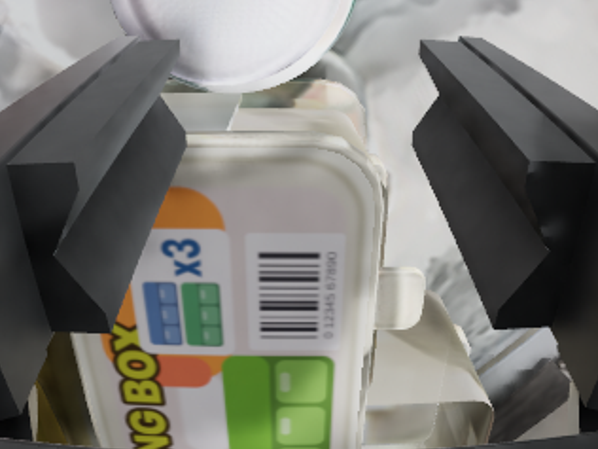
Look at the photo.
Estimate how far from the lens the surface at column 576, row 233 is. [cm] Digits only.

5.7

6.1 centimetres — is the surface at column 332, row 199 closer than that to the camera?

No

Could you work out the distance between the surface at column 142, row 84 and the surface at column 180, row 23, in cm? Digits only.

5.0

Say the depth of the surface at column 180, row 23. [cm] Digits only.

12.0

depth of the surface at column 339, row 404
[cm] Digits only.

16.4

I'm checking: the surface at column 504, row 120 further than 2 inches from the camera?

Yes

